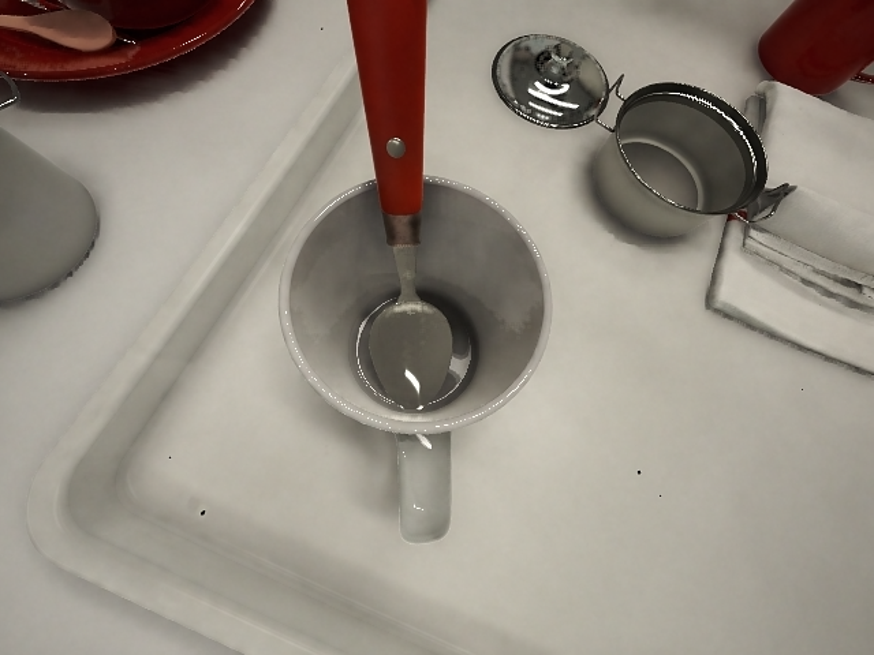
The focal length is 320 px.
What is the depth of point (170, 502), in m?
0.155
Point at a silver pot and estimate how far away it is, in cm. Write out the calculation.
Location: (687, 153)
Opposite edges: (678, 235), (701, 89)
Size in pixels = √((701 − 678)² + (235 − 89)²) = 148 px
Actual size ≈ 9.9 cm
Distance = focal length × actual size ÷ size in pixels = 320 × 9.9 ÷ 148 = 21.4 cm
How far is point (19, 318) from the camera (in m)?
0.174
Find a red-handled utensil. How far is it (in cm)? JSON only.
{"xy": [407, 344], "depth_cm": 16.1}
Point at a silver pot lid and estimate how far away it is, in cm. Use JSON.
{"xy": [551, 81], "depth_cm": 23.4}
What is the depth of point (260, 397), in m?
0.171
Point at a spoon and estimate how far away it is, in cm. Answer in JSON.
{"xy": [75, 25], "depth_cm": 19.9}
